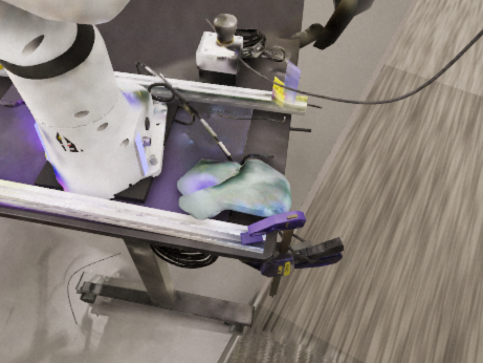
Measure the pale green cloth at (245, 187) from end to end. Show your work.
Actual span ~ 16.4 cm
Edge pixels: (180, 190), (290, 185)
Span in pixels = sqrt((290 - 180)**2 + (190 - 185)**2) = 110 px
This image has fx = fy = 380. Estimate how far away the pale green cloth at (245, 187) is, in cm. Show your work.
Distance from the camera = focal length * actual span / span in pixels = 380 * 16.4 / 110 = 56.7 cm
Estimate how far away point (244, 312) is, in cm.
119.2
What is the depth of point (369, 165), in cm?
176.8
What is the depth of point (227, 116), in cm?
67.3
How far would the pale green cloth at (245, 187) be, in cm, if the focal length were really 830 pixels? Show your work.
Distance from the camera = focal length * actual span / span in pixels = 830 * 16.4 / 110 = 123.7 cm
